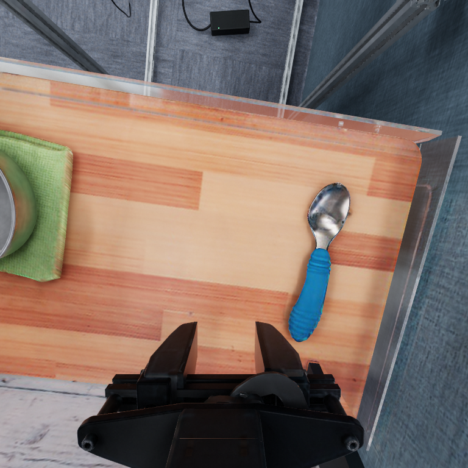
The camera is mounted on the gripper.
> How far off is the spoon seen at (334,214) from whoever took this picture?
A: 32.6 cm B: 21.3 cm
B
> What is the Euclidean distance from the gripper fingertips to the surface at (211,358)?
A: 4.6 cm B: 2.3 cm C: 9.3 cm
C
> how much further forward from fingertips to the surface at (93,275)
A: 1.3 cm B: 6.2 cm C: 2.9 cm
B
